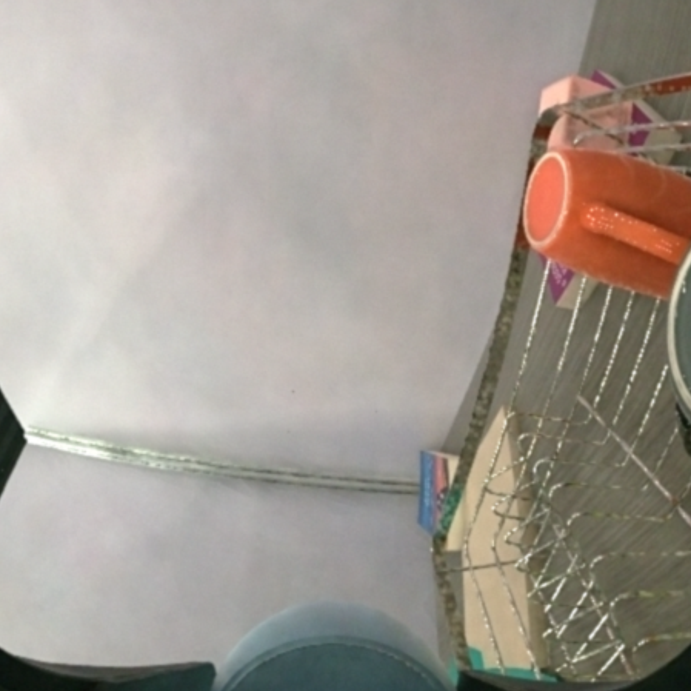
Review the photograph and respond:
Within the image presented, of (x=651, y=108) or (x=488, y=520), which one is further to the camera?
(x=488, y=520)

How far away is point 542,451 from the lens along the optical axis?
17.28 inches

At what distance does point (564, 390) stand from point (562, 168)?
0.271 metres

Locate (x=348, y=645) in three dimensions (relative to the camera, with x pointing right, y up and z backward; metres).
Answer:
(0.000, -0.059, -0.075)

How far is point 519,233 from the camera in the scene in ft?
0.994

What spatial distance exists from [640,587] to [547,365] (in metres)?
0.262

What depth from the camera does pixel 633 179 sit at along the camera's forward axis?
0.620 feet

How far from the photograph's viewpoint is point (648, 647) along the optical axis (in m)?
0.213

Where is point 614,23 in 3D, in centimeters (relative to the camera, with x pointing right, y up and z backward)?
(26.3, 32.0, -30.6)

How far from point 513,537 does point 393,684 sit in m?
0.426

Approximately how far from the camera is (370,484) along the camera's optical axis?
90.4cm

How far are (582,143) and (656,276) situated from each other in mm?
133

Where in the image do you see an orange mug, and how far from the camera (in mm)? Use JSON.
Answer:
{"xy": [642, 210], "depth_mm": 188}

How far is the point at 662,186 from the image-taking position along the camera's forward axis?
188 mm

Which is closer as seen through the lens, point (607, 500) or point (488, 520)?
point (607, 500)

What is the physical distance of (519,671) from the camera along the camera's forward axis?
0.358 metres

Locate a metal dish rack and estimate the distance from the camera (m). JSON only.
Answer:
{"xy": [631, 91], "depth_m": 0.162}

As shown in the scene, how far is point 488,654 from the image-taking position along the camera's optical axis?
0.435 meters

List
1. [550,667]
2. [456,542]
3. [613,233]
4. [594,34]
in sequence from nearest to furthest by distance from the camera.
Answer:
[613,233] < [550,667] < [594,34] < [456,542]
